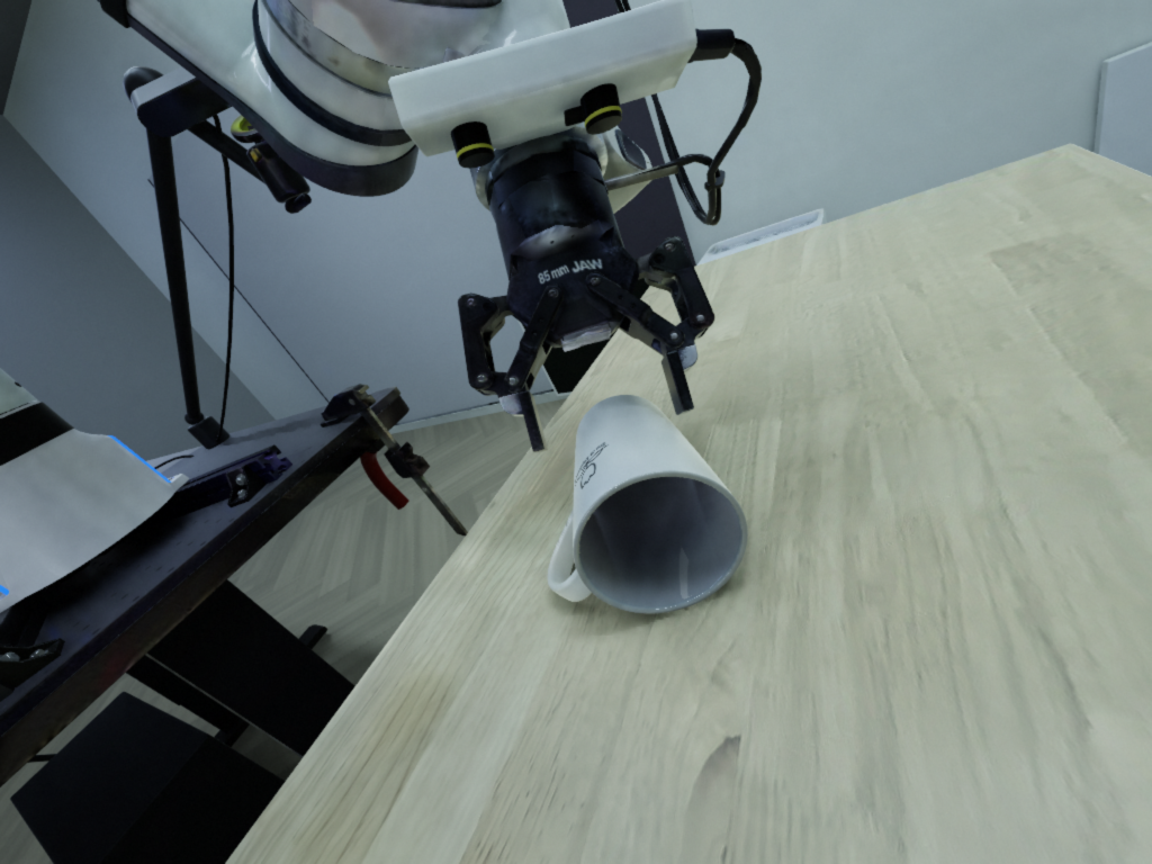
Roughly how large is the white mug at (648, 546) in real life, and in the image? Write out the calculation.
Actual size ≈ 10.3 cm
Opposite edges: (635, 612), (674, 426)
Size in pixels = sqrt((674 - 635)^2 + (612 - 426)^2) = 190 px
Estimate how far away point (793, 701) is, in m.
0.179
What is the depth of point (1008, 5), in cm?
106.4
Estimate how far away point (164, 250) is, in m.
0.552
